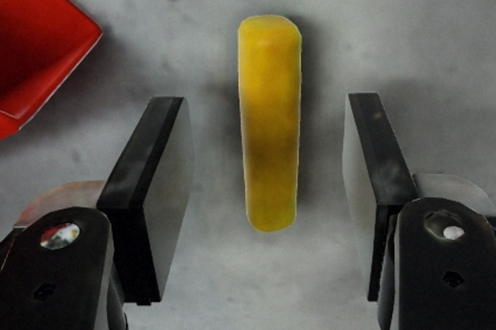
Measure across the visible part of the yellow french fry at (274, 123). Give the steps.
Physical size ≈ 1.4 cm
Edges: (241, 123), (299, 123)
Size in pixels = 299 − 241 = 58 px
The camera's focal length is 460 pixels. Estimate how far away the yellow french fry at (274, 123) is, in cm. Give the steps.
Depth = focal length × physical size ÷ size in pixels = 460 × 1.4 ÷ 58 = 11.1 cm
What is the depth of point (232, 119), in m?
0.12
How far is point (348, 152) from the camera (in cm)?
9.7
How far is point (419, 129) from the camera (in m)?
0.12
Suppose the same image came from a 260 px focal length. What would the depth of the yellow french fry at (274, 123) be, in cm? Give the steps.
Depth = focal length × physical size ÷ size in pixels = 260 × 1.4 ÷ 58 = 6.3 cm
